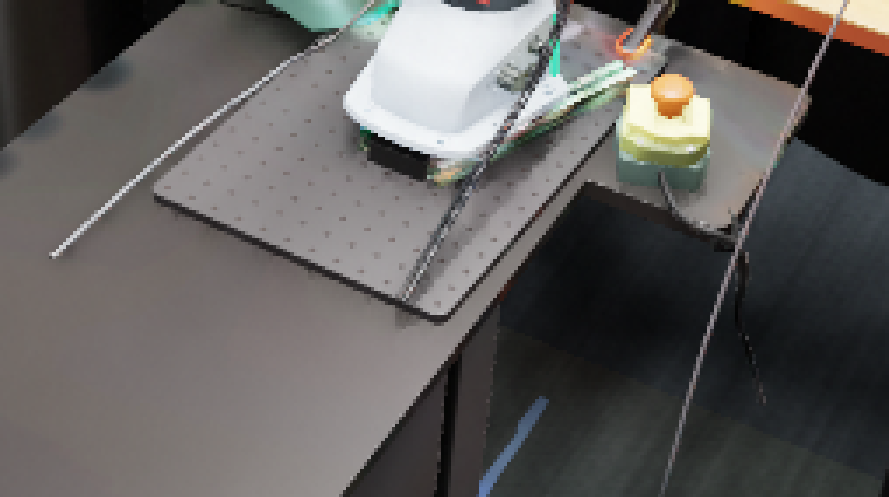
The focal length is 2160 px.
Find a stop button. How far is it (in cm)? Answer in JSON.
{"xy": [673, 138], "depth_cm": 200.0}
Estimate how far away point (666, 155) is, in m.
2.006
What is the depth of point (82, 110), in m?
2.036
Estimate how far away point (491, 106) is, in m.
1.988
